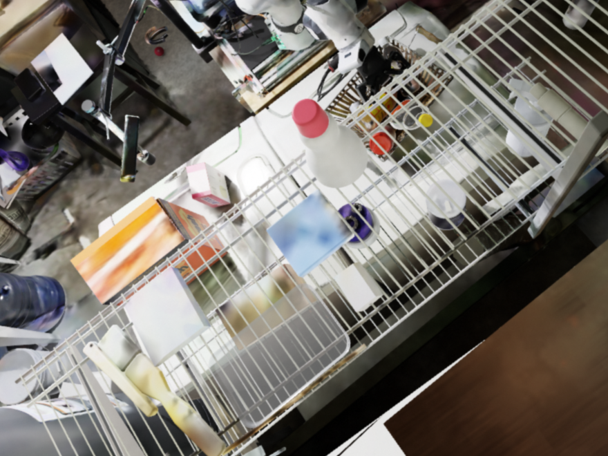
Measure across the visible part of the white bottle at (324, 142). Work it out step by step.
Actual size ≈ 8.2 cm
Opposite edges: (305, 155), (348, 127)
Size in the image = √((348 − 305)² + (155 − 127)²) = 51 px
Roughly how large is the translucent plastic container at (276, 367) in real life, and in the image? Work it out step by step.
Actual size ≈ 21.6 cm
Opposite edges: (225, 397), (330, 312)
Size in the image = √((330 − 225)² + (397 − 312)²) = 135 px
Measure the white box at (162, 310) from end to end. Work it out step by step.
Actual size ≈ 12.4 cm
Opposite edges: (147, 284), (183, 347)
Size in the image = √((183 − 147)² + (347 − 284)²) = 73 px
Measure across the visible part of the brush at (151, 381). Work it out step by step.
Actual size ≈ 28.3 cm
Opposite edges: (105, 334), (222, 454)
Size in the image = √((222 − 105)² + (454 − 334)²) = 168 px
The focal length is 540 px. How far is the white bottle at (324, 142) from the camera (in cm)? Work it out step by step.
Distance from the camera = focal length × actual size ÷ size in the image = 540 × 8.2 ÷ 51 = 86.8 cm
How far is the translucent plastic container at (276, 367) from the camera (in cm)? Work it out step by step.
Distance from the camera = focal length × actual size ÷ size in the image = 540 × 21.6 ÷ 135 = 86.4 cm
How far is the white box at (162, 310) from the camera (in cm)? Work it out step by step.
Distance from the camera = focal length × actual size ÷ size in the image = 540 × 12.4 ÷ 73 = 91.7 cm
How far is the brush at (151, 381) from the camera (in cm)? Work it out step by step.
Distance from the camera = focal length × actual size ÷ size in the image = 540 × 28.3 ÷ 168 = 91.0 cm
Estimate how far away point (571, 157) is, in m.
0.78
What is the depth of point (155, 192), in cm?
187.0
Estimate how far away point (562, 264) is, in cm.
230.2
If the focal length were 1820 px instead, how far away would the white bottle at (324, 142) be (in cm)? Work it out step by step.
Distance from the camera = focal length × actual size ÷ size in the image = 1820 × 8.2 ÷ 51 = 292.6 cm
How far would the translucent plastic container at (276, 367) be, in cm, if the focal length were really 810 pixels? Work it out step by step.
Distance from the camera = focal length × actual size ÷ size in the image = 810 × 21.6 ÷ 135 = 129.6 cm
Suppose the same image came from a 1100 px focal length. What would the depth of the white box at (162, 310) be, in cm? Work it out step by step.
Distance from the camera = focal length × actual size ÷ size in the image = 1100 × 12.4 ÷ 73 = 186.8 cm
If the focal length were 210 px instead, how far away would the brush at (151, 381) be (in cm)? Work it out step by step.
Distance from the camera = focal length × actual size ÷ size in the image = 210 × 28.3 ÷ 168 = 35.4 cm
